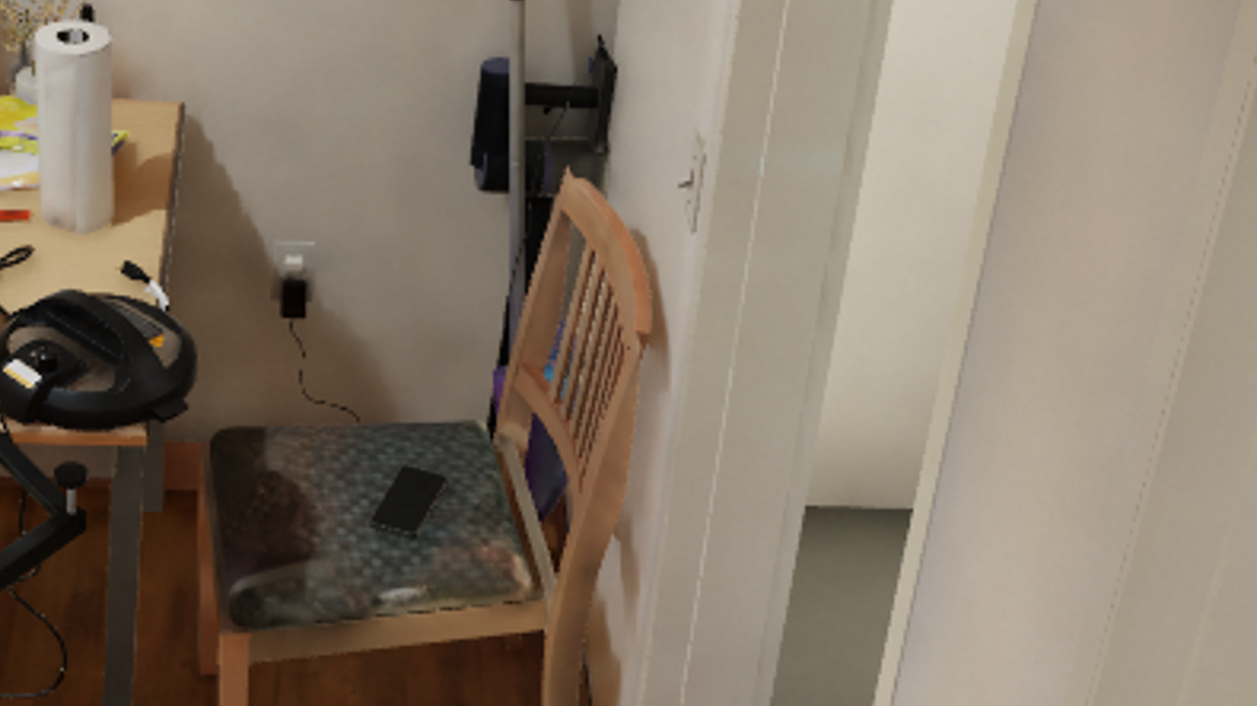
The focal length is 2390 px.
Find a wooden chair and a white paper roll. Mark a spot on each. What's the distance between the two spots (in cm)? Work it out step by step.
Wooden chair: at (351, 583), depth ≈ 323.0 cm
White paper roll: at (77, 52), depth ≈ 324.2 cm
Offset in the image plane ≈ 81.0 cm
Depth offset = 324.2 - 323.0 = 1.2 cm
Straight-line distance = √(offset in the image plane² + depth offset²) = √(81.0² + 1.2²) = 81.0 cm
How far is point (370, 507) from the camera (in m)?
3.349
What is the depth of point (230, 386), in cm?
405.1
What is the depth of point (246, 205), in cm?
387.4
